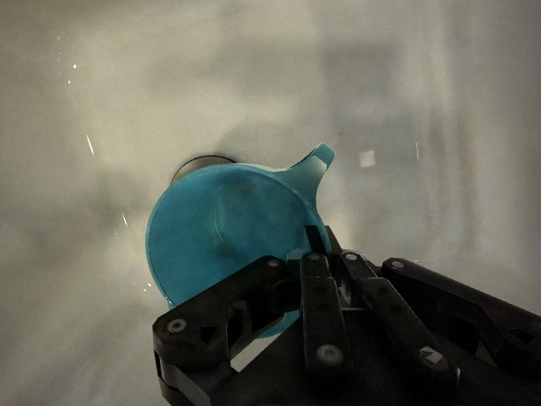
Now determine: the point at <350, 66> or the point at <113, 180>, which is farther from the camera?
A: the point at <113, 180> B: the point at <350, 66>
A

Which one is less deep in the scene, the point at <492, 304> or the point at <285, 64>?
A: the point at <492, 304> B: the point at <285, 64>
A

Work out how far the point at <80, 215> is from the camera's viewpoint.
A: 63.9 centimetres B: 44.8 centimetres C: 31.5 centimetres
C

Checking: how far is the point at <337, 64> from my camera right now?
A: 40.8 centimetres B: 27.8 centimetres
B

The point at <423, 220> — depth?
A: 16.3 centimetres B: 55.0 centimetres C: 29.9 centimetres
C

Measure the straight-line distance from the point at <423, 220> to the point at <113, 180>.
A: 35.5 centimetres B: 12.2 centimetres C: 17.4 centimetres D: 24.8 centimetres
A

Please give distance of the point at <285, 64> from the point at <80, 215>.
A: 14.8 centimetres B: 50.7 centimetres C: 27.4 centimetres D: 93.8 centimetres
C

